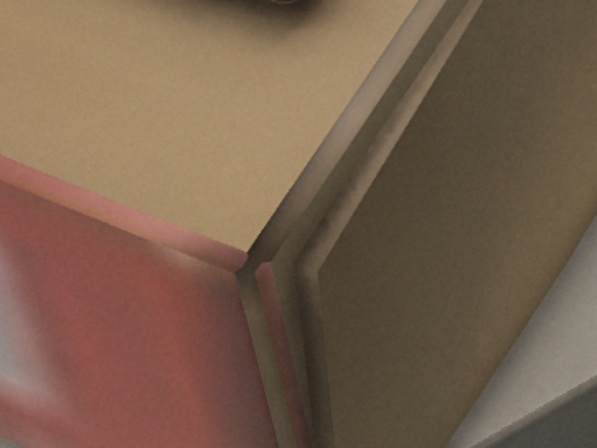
pixel (385, 313) distance from viewpoint - 33.0cm
lens-to-pixel (264, 317) distance - 30.4cm
pixel (142, 361) z distance from camera - 33.1cm
farther one between pixel (264, 79) and pixel (352, 402) - pixel (264, 79)
